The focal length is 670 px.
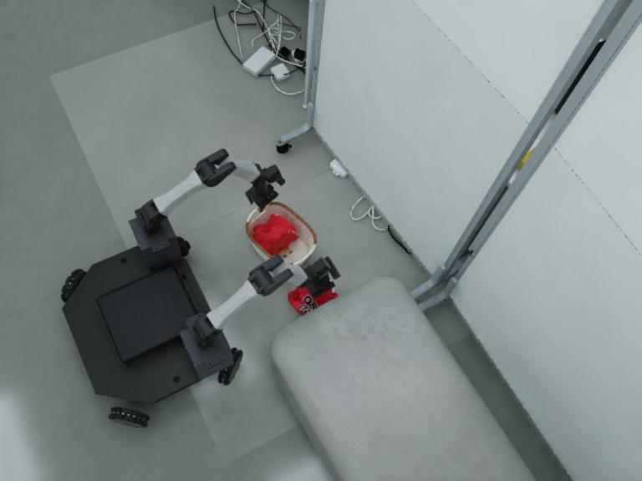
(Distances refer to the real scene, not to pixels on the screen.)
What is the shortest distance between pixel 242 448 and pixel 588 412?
1.287m

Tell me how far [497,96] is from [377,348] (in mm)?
1011

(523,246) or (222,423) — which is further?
(222,423)

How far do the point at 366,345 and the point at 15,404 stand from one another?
4.626 feet

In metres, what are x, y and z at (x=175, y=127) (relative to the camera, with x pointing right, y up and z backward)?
(-0.700, 0.547, -3.235)

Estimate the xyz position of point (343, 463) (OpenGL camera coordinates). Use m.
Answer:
(0.078, -0.763, -2.285)

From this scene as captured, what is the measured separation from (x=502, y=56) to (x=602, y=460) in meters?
1.447

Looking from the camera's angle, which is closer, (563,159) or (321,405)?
(563,159)

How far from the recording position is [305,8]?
360.8 centimetres

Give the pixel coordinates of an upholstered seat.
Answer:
(420, 398)

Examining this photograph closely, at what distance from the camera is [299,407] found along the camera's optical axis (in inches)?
95.24

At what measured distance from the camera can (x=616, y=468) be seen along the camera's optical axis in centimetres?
226.2

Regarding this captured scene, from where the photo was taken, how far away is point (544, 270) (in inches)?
83.80

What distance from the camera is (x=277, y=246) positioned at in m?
2.915

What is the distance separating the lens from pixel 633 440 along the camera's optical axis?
6.880 ft

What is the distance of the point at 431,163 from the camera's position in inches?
95.25

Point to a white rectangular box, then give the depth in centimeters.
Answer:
(253, 65), 337.7 centimeters

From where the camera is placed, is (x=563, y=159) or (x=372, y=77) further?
(x=372, y=77)

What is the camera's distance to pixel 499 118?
1953 mm
